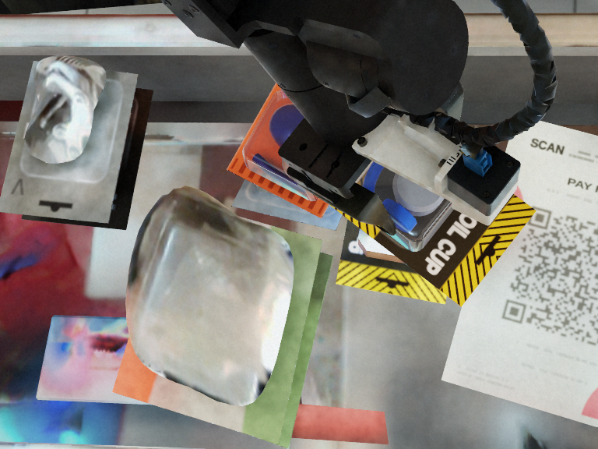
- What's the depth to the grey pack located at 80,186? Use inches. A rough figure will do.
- 27 inches or so.
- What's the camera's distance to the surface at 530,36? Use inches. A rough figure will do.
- 14 inches, roughly.
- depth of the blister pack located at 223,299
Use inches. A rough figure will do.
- Roughly 24 inches from the viewpoint.
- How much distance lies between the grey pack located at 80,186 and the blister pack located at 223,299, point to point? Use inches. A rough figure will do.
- Around 6 inches.
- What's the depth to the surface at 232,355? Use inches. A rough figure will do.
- That's 23 inches.
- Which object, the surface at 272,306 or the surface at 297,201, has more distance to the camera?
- That's the surface at 297,201.
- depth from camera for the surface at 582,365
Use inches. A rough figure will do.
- Looks like 27 inches.
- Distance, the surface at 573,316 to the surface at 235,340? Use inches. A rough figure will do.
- approx 11 inches
